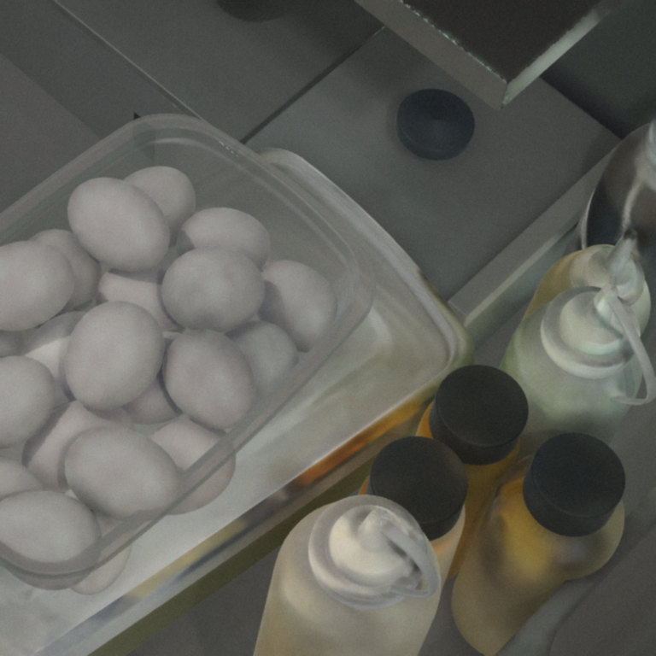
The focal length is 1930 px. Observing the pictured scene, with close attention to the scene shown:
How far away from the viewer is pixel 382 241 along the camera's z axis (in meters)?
1.059

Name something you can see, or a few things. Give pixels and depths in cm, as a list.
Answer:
- white egg (125, 235): 95.6 cm

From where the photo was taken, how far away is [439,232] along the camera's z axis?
1094 millimetres

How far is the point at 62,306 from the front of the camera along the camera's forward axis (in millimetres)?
947

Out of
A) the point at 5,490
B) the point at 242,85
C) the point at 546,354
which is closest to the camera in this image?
the point at 5,490

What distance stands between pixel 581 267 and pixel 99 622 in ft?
1.049

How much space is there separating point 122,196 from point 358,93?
0.736 ft

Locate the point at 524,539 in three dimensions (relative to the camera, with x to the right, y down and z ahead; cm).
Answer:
(9.8, 10.5, 95.9)

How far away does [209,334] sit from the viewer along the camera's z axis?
93.4 cm

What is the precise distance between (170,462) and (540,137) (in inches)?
13.96

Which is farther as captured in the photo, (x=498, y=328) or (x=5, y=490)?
(x=498, y=328)

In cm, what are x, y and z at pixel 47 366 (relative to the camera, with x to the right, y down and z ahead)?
(-13.8, 1.9, 94.7)

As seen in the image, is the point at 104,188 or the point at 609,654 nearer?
the point at 104,188

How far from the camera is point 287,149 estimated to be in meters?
1.110

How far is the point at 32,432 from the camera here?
0.926 m

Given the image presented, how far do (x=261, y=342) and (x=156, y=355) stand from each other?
62 millimetres

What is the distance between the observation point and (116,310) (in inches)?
36.39

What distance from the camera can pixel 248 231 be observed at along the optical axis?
1001 mm
